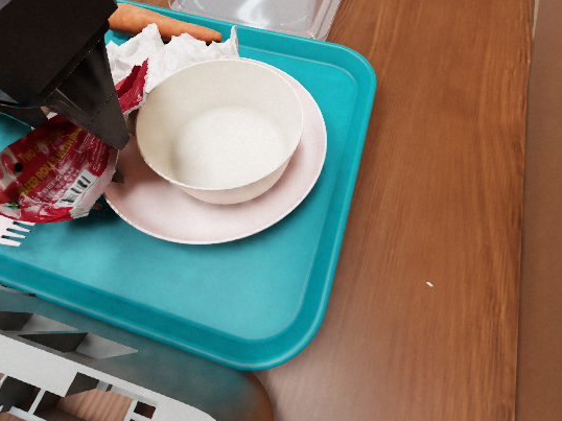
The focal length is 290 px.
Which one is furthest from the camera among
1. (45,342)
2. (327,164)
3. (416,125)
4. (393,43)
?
(393,43)

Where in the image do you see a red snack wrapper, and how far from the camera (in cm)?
(46, 179), 20.2 cm

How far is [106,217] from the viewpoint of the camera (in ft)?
0.735

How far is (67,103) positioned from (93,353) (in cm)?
12.3

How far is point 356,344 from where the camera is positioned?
0.638ft

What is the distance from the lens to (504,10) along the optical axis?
34.5 centimetres

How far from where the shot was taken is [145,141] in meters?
0.202

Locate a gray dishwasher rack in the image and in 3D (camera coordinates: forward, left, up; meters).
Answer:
[40,340], at (0.117, 0.098, -0.052)

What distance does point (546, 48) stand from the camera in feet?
0.934

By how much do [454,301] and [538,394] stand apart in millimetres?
61

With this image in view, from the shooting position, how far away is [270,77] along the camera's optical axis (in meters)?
0.224

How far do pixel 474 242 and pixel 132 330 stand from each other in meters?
0.252

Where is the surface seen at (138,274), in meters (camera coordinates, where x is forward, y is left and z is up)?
(0.207, 0.103, -0.045)

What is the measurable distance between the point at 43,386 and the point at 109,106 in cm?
13.9

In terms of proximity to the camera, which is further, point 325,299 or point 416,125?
point 416,125

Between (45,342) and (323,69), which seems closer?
(45,342)

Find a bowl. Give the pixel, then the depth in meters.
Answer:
(225, 124), 0.254 meters

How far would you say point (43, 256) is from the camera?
0.211m

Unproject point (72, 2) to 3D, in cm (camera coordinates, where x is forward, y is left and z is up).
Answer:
(10.3, 7.8, 7.7)

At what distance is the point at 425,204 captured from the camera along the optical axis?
0.237 m
